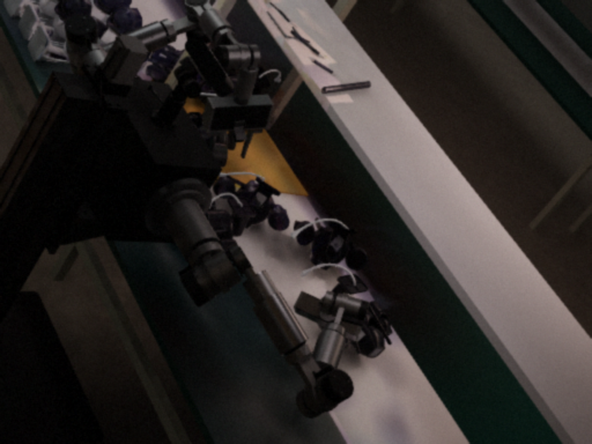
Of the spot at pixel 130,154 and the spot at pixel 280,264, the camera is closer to the spot at pixel 130,154.
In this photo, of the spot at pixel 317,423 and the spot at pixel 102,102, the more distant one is the spot at pixel 317,423.
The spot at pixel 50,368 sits 2.92 m from the camera.
